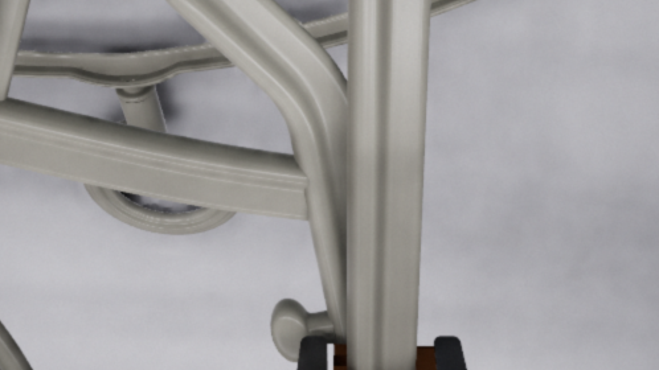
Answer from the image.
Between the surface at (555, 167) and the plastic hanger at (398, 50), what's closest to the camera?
the plastic hanger at (398, 50)
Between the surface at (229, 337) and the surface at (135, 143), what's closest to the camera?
the surface at (135, 143)
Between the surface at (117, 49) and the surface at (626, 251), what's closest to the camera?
the surface at (117, 49)
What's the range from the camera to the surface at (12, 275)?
35.4 cm
